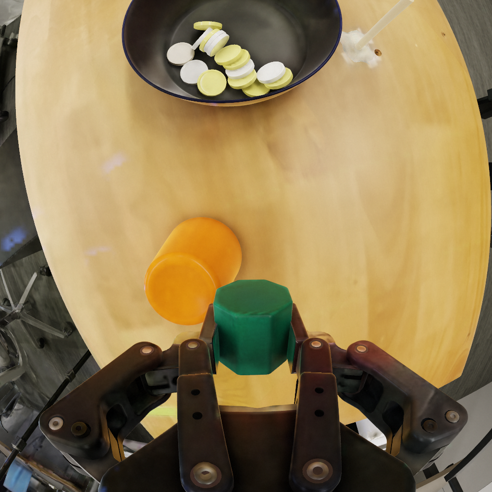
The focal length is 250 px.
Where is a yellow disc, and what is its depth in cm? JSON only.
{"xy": [208, 79], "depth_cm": 18.5}
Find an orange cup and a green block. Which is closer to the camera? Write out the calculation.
Orange cup: at (176, 295), depth ~ 16.3 cm
Green block: at (242, 302), depth ~ 11.2 cm
Depths: 11.2 < 16.3
Closer to the camera: green block
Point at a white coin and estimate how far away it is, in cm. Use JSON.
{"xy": [236, 73], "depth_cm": 17.9}
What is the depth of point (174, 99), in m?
0.201
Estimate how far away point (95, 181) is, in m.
0.223
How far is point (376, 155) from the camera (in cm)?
21.1
